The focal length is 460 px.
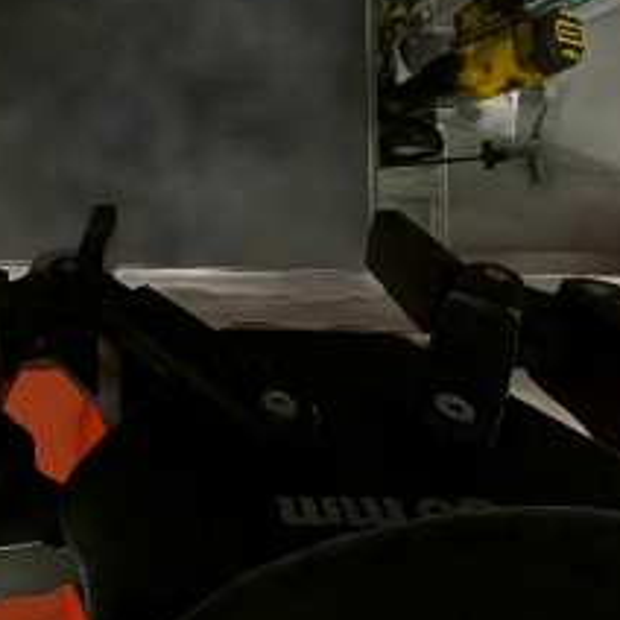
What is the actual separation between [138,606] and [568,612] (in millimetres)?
41

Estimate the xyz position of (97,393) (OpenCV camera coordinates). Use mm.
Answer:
(-47, 17, 97)

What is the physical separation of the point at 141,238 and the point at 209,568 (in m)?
0.19

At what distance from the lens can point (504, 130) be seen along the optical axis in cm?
71.9

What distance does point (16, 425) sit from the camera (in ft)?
0.20

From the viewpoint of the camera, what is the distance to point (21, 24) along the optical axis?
17.1cm

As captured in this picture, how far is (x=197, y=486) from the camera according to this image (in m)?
0.07

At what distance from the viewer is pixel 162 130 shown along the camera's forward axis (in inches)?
8.61

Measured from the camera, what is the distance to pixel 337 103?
27.0cm

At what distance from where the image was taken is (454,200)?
889mm

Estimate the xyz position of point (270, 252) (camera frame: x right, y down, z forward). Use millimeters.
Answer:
(-26, -36, 261)

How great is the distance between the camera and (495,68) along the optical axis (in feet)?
1.49
